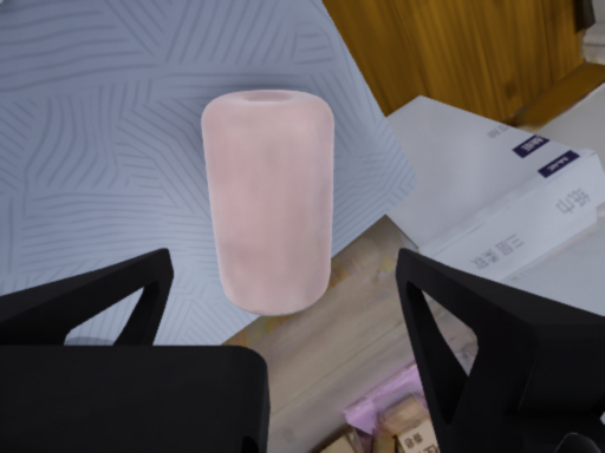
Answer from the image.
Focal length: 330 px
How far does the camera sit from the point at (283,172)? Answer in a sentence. Along the camera's viewing axis, the point at (283,172) is 13.7 centimetres out.
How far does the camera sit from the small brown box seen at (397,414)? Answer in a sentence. Along the camera's viewing axis, the small brown box seen at (397,414) is 52.8 centimetres out.
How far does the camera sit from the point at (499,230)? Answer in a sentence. Along the camera's viewing axis, the point at (499,230) is 55.3 centimetres out.
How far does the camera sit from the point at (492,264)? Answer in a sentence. Along the camera's viewing axis, the point at (492,264) is 59.6 centimetres out.
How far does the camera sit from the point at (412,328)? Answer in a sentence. Along the camera's viewing axis, the point at (412,328) is 12.2 centimetres out.
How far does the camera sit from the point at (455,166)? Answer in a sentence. Along the camera's viewing axis, the point at (455,166) is 68.9 centimetres out.
